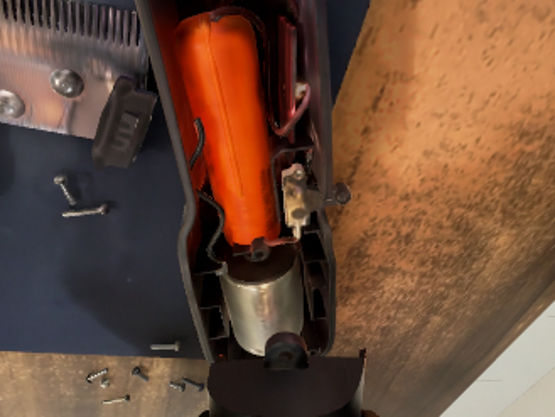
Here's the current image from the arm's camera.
[request] From this vantage point, how far off is pixel (78, 304)?
[reply] 0.155 m
[request] Let me know the depth of pixel (36, 188).
[reply] 0.117 m
[request] does the black ridged block seen at (135, 115) sit further than 0.06 m away from the lens
[reply] Yes
[request] Looking at this photo, what's the depth of pixel (32, 61)?
[reply] 0.089 m
[request] How far away does the orange battery seen at (216, 76) sit from the point where this was shot?
[reply] 0.074 m
[request] Depth reading at pixel (198, 193)?
[reply] 0.090 m
